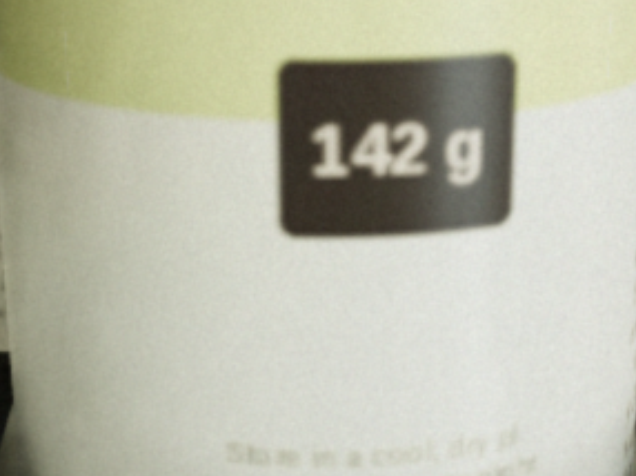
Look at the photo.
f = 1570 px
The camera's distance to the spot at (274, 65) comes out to 101 mm.
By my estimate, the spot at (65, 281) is 114 mm from the camera.
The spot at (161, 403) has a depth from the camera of 112 mm.
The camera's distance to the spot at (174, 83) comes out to 104 mm.
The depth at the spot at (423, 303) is 107 mm.
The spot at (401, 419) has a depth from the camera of 109 mm.
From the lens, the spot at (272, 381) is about 108 mm away.
